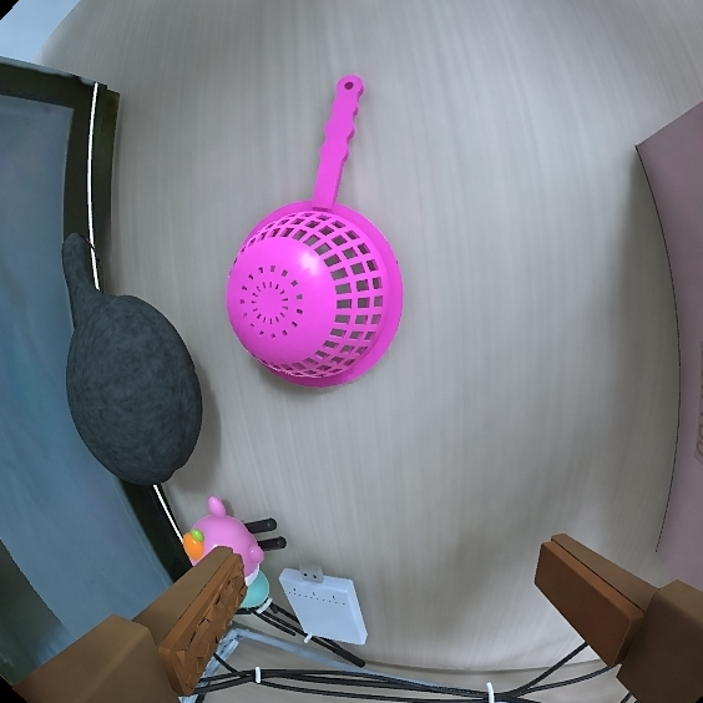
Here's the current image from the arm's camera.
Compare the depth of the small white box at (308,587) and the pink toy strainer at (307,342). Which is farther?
The small white box.
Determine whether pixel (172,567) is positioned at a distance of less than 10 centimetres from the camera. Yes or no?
No.
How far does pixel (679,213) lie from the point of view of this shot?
7 centimetres.
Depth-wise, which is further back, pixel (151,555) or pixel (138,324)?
Pixel (151,555).
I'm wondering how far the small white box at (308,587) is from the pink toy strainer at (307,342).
16 centimetres.
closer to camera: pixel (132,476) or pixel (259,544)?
Pixel (132,476).
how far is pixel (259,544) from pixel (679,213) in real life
25 centimetres.
